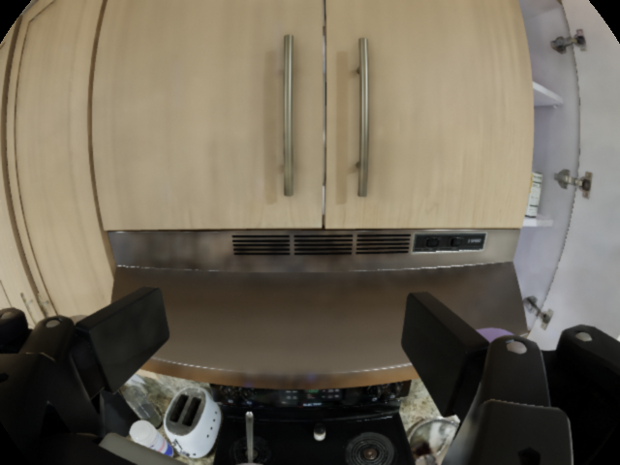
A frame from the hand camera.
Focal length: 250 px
> Gripper aimed at the point at (210, 242), within 2 inches?
no
> Am I supposed to move up or down in my camera frame to point at the door @ (458, 150)?
up
> What's the horizontal offset of the point at (404, 161) from the tool tip in this view? (in inches) Leave out the unit. Use signs: + is right.
5.5
> Is the point at (477, 217) right of the gripper or left of it?
right
> Given the wrist camera frame, should the end effector be moved up or down to point directly at the point at (477, 217)?
up
